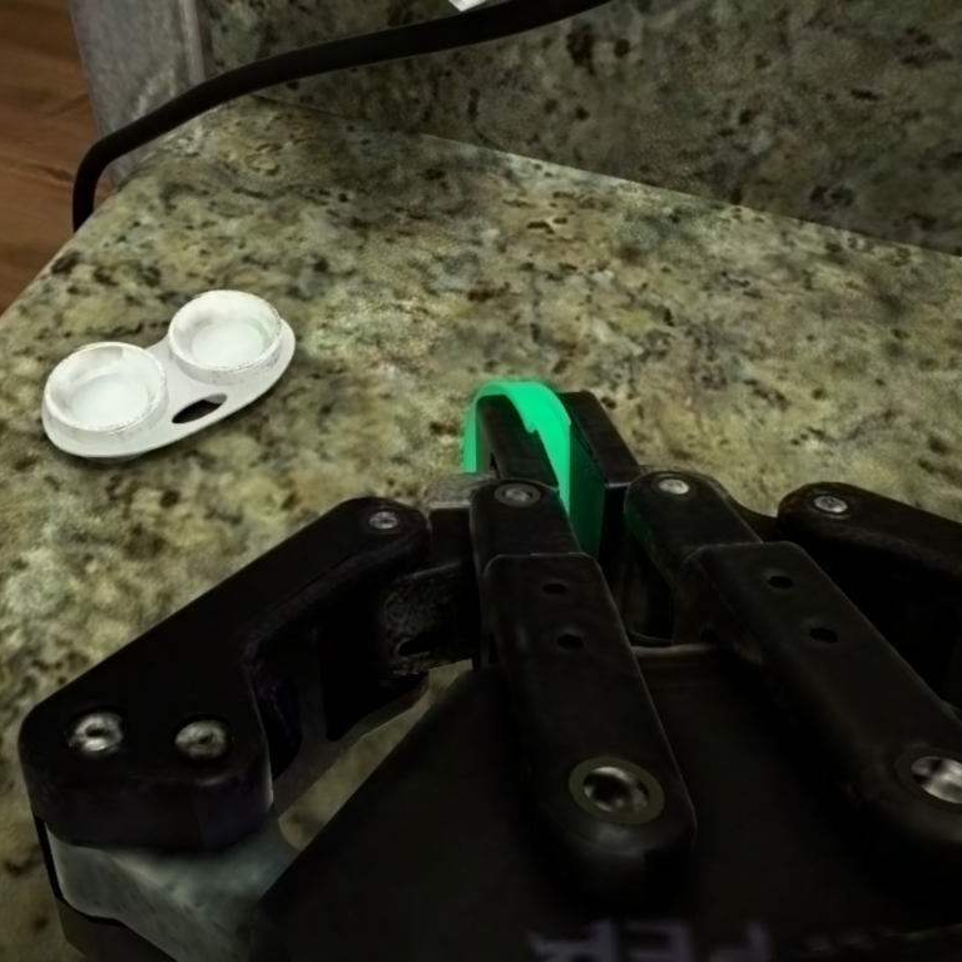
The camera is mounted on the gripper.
Q1. pointing line of jaws within 0.044 metres of the power cord
A1. No.

Q2. Along the line the hand is pointing, how far ahead of the fingertips does the power cord lie? Tell me briefly.
A2. Something like 0.079 metres.

